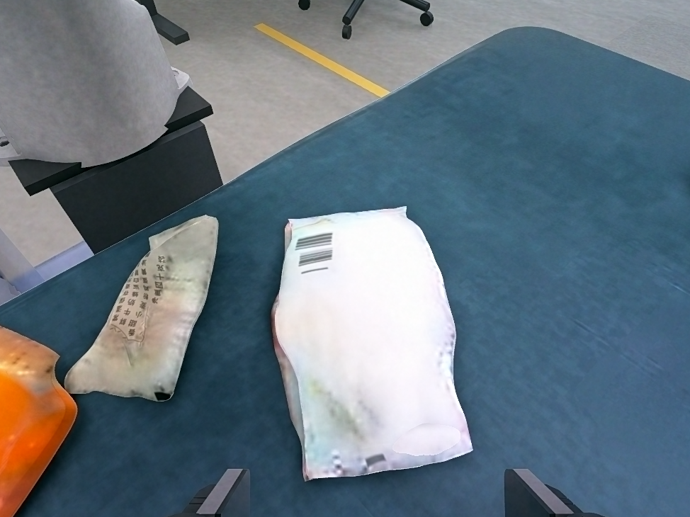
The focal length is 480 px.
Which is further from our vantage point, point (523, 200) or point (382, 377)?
point (523, 200)

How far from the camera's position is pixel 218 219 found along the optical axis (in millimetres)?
368

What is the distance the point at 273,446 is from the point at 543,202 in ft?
0.85

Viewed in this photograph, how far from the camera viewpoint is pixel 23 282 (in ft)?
1.70

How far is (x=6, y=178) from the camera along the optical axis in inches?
62.40

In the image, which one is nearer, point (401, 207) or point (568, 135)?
point (401, 207)

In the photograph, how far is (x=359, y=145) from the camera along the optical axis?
41.8 centimetres

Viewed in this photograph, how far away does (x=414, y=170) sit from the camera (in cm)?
39.5

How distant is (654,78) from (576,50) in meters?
0.08

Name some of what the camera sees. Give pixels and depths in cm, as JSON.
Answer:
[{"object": "white bag", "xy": [397, 395], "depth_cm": 25.4}, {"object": "white packet", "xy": [168, 314], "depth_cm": 28.8}]

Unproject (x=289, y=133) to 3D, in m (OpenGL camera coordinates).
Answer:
(-0.192, 0.432, -1.679)

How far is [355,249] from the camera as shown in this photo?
0.31 m

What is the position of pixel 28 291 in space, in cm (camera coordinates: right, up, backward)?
(-21.5, -2.2, -33.1)

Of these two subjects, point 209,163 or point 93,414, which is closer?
point 93,414

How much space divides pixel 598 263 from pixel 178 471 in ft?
0.95

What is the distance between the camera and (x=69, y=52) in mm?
357

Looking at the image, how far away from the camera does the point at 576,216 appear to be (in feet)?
1.16

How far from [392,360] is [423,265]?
0.07 m
